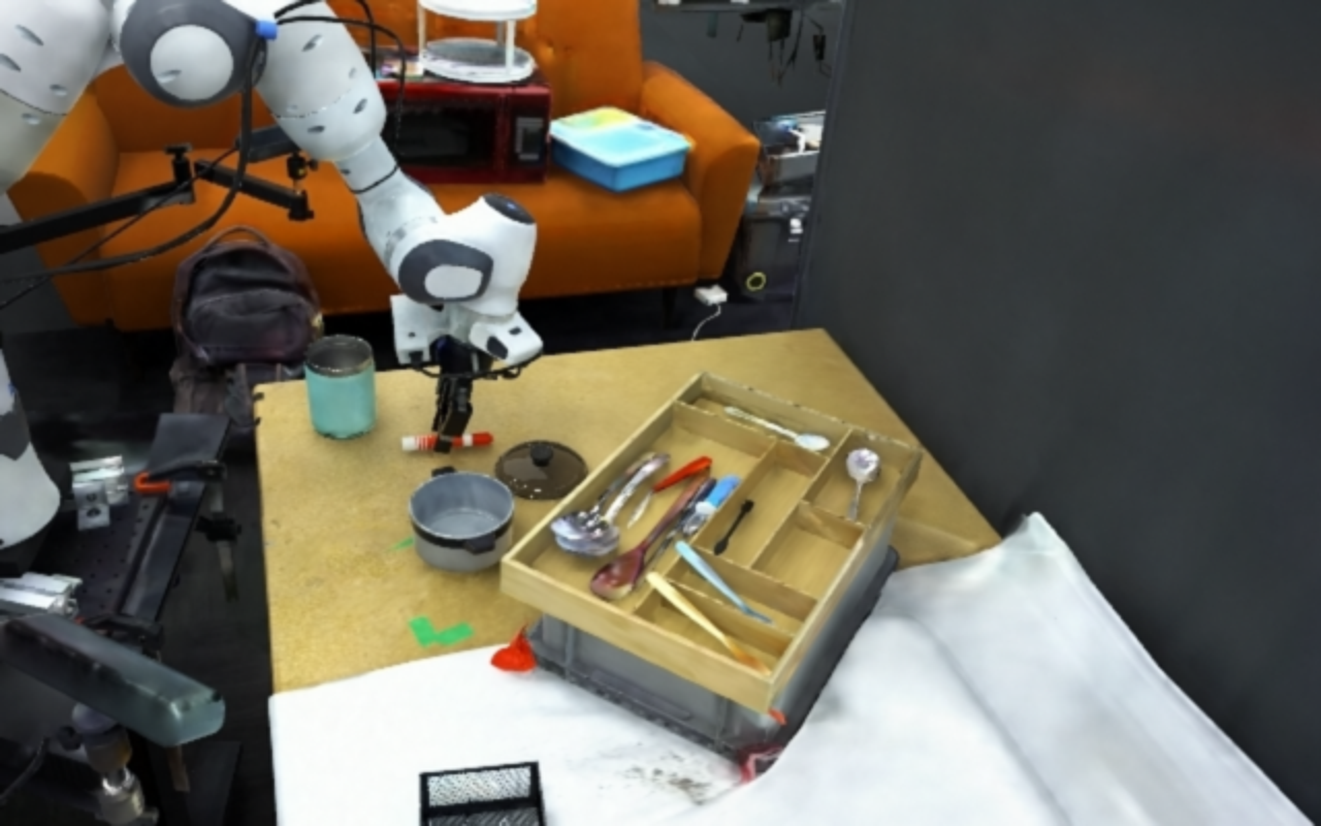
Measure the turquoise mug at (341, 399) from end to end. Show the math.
Actual span ≈ 14.2 cm
Edges: (337, 336), (344, 439)
Apparent span = √((344 − 337)² + (439 − 336)²) = 103 px
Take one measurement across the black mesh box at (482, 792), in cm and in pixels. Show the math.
Actual span ≈ 11.4 cm
Edges: (419, 792), (542, 792)
Apparent span = 542 − 419 = 123 px
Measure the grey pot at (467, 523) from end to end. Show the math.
Actual span ≈ 11.9 cm
Edges: (411, 519), (513, 519)
Apparent span = 513 − 411 = 102 px
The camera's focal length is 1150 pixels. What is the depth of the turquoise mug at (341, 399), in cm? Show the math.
Depth = focal length × actual span / apparent span = 1150 × 14.2 / 103 = 158.5 cm
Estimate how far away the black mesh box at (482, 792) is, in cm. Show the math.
Depth = focal length × actual span / apparent span = 1150 × 11.4 / 123 = 106.6 cm
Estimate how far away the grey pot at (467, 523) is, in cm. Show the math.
Depth = focal length × actual span / apparent span = 1150 × 11.9 / 102 = 134.2 cm
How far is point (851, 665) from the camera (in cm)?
119.8
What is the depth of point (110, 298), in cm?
264.5
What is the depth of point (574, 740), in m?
1.173
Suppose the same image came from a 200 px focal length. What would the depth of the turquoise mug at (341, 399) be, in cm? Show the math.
Depth = focal length × actual span / apparent span = 200 × 14.2 / 103 = 27.6 cm
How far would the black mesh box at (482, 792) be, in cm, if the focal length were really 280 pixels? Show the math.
Depth = focal length × actual span / apparent span = 280 × 11.4 / 123 = 26.0 cm
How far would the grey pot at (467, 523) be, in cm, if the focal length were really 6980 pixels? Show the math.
Depth = focal length × actual span / apparent span = 6980 × 11.9 / 102 = 814.3 cm
